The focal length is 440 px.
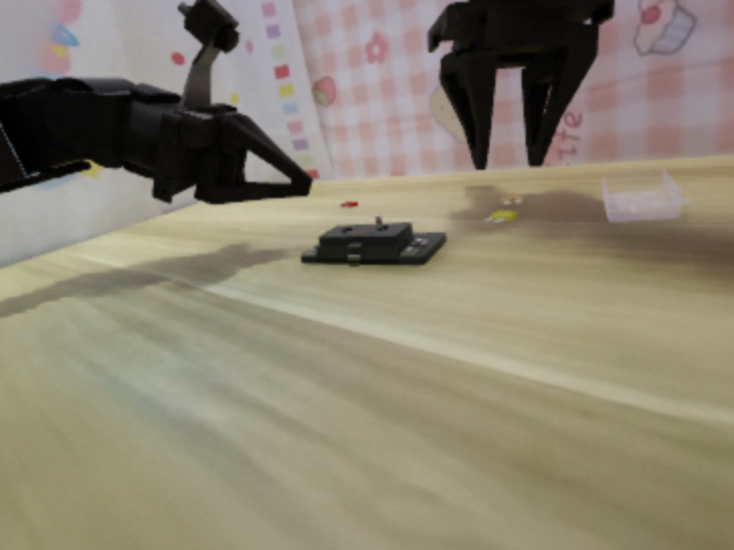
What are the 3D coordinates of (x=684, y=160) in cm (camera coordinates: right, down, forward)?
(26.6, -9.8, 39.8)

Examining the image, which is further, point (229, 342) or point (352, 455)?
point (229, 342)

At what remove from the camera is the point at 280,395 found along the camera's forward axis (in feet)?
0.580

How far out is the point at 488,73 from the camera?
281 mm

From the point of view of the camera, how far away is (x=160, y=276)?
365 millimetres

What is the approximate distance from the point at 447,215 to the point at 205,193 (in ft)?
0.651

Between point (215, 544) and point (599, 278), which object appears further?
point (599, 278)

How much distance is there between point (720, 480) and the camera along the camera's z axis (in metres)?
0.117

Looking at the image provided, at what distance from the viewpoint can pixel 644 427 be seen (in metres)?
0.136

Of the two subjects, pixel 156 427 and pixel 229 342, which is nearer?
pixel 156 427

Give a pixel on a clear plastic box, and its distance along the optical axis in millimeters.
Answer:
[639,199], 281 millimeters

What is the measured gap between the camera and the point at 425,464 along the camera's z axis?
13.4cm

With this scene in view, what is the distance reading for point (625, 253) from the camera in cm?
24.6

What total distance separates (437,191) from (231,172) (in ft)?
0.746

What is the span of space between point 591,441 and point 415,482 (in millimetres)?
51

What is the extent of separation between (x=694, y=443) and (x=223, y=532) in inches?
5.10

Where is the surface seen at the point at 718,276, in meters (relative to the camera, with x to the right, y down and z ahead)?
(0.152, 0.000, 0.209)

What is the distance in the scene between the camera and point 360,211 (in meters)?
0.449
